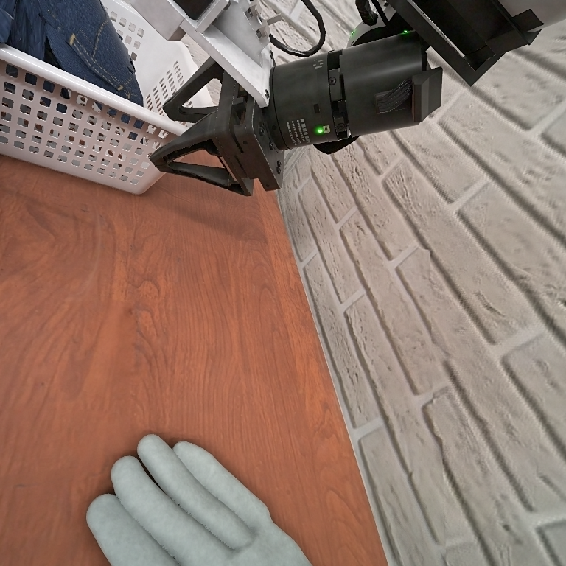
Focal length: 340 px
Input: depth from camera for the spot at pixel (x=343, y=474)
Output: 0.299 m
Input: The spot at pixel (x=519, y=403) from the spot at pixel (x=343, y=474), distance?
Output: 0.156 m
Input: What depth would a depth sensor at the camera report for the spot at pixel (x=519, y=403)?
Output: 0.275 m
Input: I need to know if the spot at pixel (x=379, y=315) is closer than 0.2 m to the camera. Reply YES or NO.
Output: NO
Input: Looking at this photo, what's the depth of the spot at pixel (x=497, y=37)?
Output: 0.186 m
